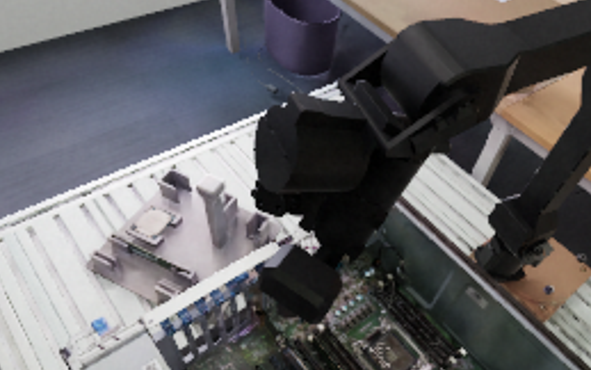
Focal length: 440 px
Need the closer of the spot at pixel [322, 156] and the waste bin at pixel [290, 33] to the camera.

The spot at pixel [322, 156].

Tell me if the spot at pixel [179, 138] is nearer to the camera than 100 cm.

No.

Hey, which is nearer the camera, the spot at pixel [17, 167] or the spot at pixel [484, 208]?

The spot at pixel [484, 208].

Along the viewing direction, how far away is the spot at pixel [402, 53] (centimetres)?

About 29.8 cm.

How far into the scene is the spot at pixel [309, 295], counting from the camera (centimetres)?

About 32.9 cm.

